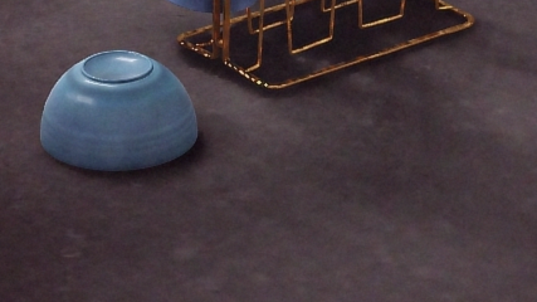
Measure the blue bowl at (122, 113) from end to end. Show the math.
Actual span ≈ 11.3 cm
Opposite edges: (44, 110), (194, 110)
Span in the image = 194 - 44 = 150 px
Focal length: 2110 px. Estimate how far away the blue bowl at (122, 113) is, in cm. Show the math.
Depth = focal length * actual span / span in the image = 2110 * 11.3 / 150 = 159.0 cm
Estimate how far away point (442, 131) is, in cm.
162.7
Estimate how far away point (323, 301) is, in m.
1.397
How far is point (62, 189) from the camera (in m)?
1.535
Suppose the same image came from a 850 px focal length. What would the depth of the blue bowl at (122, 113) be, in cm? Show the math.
Depth = focal length * actual span / span in the image = 850 * 11.3 / 150 = 64.0 cm
